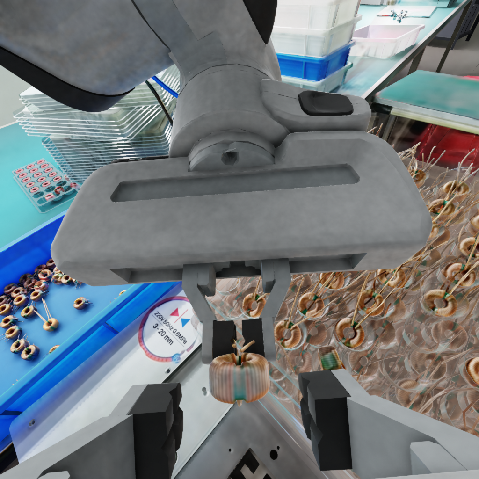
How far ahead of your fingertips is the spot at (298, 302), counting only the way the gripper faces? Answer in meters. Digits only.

0.127

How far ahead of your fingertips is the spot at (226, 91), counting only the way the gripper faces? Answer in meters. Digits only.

0.055

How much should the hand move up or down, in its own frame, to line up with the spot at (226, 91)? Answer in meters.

0.139 up

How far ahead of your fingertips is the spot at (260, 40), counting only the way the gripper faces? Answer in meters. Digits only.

0.073

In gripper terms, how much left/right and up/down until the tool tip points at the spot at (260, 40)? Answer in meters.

0.015 to the right, 0.186 up

